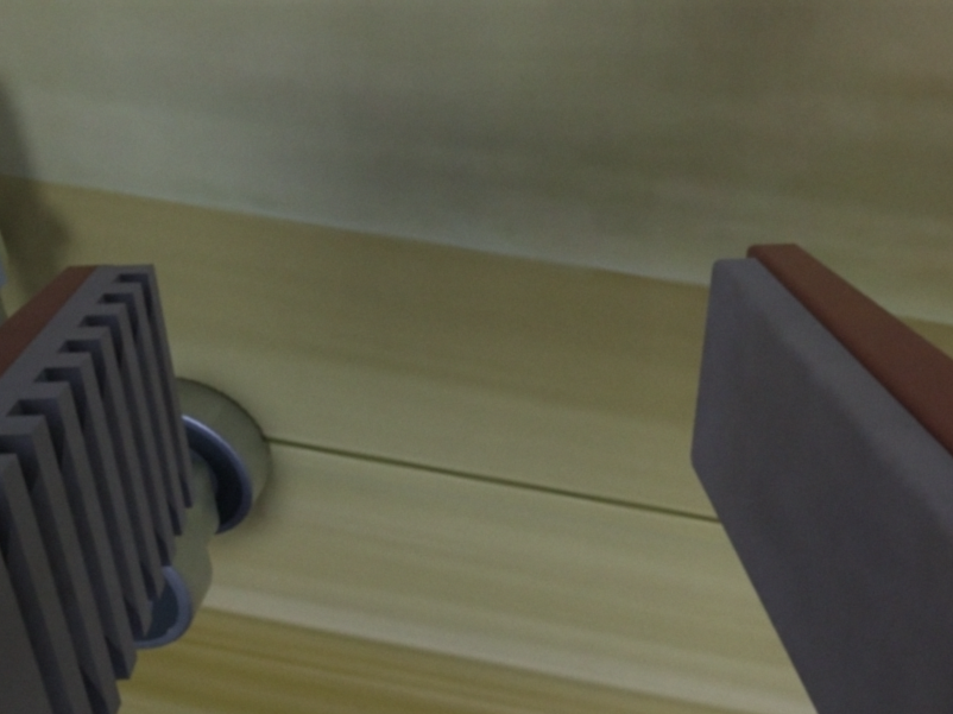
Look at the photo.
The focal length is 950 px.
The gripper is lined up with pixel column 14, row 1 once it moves 6.4 centimeters left and 2.0 centimeters up.
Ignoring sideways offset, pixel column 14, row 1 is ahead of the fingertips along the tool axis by 9.8 centimeters.
